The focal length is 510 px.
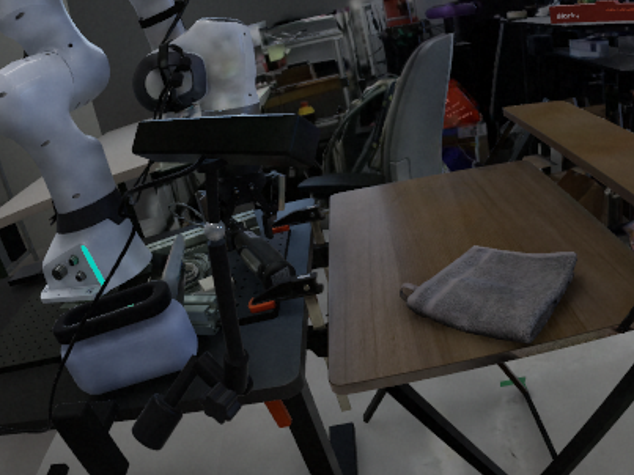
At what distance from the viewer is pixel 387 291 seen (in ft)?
2.306

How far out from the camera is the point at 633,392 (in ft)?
1.689

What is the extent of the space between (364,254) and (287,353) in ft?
0.853

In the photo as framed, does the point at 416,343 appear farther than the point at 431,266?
No

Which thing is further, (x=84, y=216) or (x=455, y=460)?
(x=455, y=460)

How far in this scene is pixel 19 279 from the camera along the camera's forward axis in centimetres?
109.9

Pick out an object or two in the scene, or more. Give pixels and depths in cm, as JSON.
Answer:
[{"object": "gray folded towel", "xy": [532, 288], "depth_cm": 58.7}]

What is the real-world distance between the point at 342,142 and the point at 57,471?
4.726ft

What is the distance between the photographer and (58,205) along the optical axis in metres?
0.755

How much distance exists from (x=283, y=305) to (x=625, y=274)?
47.9cm

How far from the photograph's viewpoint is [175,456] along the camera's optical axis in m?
1.476

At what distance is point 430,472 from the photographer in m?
1.195

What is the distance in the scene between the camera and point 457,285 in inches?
24.65

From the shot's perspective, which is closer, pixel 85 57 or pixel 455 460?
pixel 85 57

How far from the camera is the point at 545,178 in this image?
0.948 meters

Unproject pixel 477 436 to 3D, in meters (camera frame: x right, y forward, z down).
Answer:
(0.423, 1.259, 0.541)

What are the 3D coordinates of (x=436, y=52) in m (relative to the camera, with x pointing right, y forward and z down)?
(0.336, 1.414, -0.551)

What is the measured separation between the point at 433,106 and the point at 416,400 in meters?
1.112
